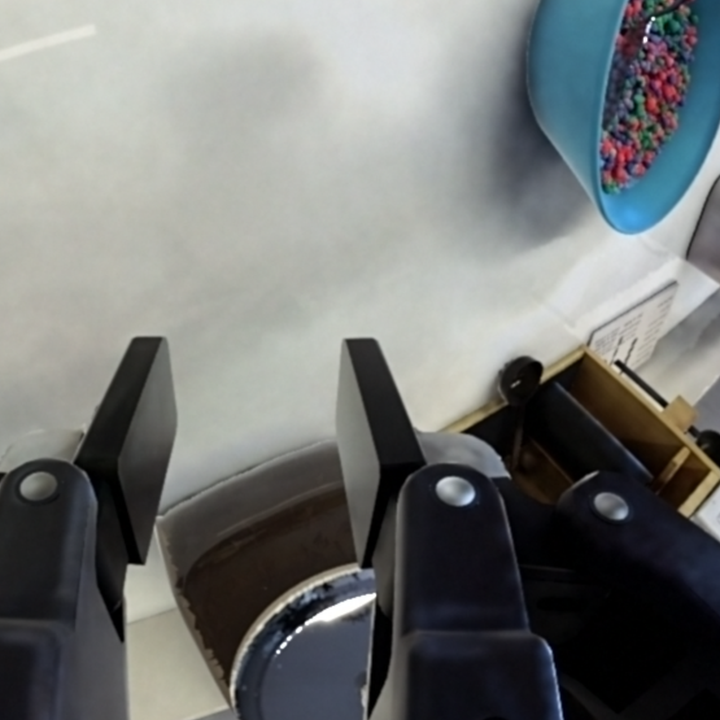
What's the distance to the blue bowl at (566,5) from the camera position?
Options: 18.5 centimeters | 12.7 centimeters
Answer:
18.5 centimeters
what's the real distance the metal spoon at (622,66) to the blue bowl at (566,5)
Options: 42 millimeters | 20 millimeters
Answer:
42 millimeters
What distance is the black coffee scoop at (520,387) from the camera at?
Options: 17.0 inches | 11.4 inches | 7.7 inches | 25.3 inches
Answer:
17.0 inches
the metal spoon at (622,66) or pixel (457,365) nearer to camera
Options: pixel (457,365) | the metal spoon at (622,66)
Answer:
the metal spoon at (622,66)
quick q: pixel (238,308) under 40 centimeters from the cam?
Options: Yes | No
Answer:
Yes
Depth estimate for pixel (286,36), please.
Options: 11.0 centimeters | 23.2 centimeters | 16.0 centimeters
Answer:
16.0 centimeters
